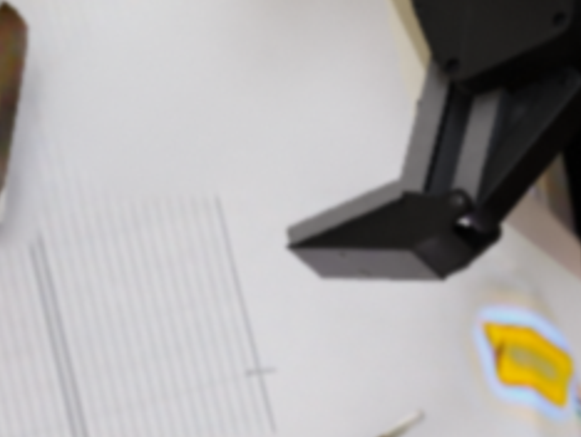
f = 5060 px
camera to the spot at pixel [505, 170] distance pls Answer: 1.46 m.
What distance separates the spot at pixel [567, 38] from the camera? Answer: 1.45 m.
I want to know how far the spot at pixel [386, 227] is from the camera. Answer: 1.46 m.
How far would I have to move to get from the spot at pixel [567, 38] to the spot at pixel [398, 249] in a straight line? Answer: 0.08 m.
